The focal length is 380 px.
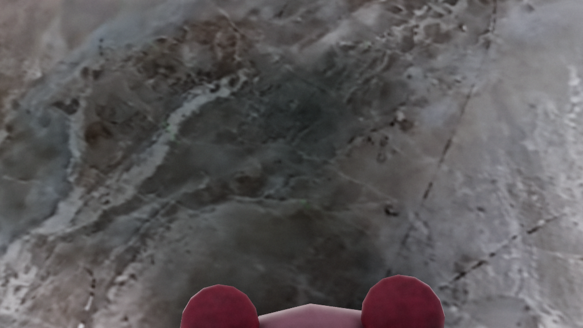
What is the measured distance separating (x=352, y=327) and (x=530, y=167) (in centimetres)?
9.2

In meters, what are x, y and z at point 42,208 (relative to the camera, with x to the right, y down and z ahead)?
(-0.091, 0.016, 0.138)

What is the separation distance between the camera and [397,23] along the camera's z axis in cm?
13.8

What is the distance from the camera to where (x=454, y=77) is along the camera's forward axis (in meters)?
0.13

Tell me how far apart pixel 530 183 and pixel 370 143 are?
55 millimetres

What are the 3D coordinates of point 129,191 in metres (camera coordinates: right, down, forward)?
(-0.059, 0.010, 0.137)

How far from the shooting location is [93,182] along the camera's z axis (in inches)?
5.43

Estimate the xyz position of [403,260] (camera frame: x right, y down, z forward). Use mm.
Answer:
(38, 33, 128)

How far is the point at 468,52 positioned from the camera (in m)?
0.14

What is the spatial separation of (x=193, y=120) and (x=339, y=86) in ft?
0.18

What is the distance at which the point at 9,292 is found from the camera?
5.32 inches

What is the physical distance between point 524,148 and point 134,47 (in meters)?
0.14

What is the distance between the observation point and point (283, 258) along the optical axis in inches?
5.13

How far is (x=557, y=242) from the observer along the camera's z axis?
0.12 metres

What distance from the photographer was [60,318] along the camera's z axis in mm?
133

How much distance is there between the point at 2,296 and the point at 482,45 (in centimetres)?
19.3

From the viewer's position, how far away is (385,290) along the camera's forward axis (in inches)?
2.98

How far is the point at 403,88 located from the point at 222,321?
0.10m
